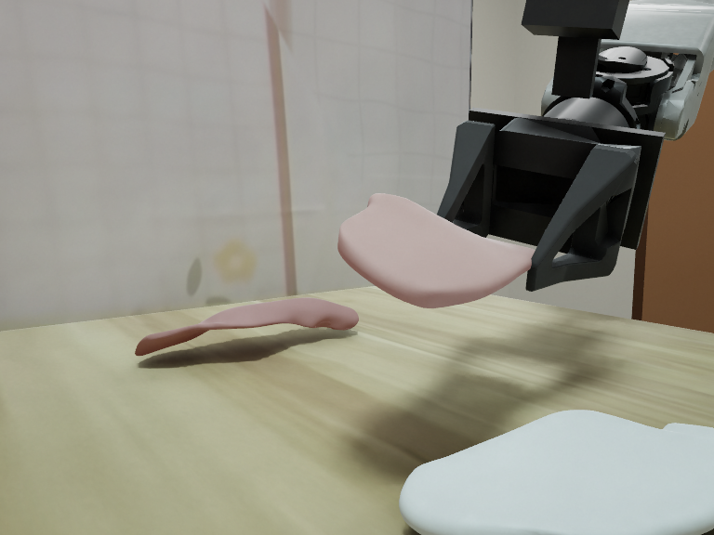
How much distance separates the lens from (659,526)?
13.6cm

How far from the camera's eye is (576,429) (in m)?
0.202

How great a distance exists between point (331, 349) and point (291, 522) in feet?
0.653

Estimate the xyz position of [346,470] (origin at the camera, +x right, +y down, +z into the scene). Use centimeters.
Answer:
(-0.4, 7.4, 20.6)

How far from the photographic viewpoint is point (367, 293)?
58.6 centimetres

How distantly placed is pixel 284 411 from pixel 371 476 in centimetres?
7.3

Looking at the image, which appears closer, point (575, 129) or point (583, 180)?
point (583, 180)

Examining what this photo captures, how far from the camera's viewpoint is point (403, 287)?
0.572ft

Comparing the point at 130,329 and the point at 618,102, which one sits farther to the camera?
the point at 130,329

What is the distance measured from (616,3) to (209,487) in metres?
0.261

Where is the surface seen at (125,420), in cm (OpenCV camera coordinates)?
(-10.4, 6.9, 25.3)

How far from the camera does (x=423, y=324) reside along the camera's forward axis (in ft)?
1.456

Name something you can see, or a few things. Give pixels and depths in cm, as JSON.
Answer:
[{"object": "pink ankle sock", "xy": [414, 241], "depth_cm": 19.7}]

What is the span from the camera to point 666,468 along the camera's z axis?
6.78 inches

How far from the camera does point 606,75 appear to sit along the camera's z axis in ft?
1.117

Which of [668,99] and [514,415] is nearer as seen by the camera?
[514,415]

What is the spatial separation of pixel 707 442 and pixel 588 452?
44 millimetres

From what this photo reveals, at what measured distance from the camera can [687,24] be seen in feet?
1.347
